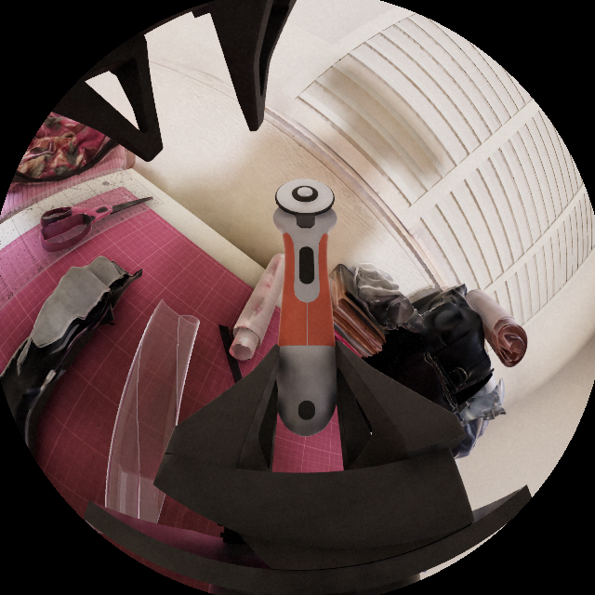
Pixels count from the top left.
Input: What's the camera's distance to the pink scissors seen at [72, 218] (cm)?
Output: roughly 14.3 cm
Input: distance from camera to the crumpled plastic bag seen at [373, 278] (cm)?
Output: roughly 35.4 cm
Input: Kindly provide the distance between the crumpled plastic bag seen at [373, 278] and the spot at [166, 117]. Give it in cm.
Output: roughly 54.1 cm
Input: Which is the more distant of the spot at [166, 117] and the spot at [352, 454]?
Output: the spot at [166, 117]
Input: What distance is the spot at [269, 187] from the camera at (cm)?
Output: roughly 36.4 cm
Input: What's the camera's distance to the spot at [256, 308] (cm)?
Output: roughly 27.5 cm
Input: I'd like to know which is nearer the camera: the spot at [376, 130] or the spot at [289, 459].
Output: the spot at [289, 459]
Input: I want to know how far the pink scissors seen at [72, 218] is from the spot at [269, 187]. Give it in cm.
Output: roughly 33.4 cm
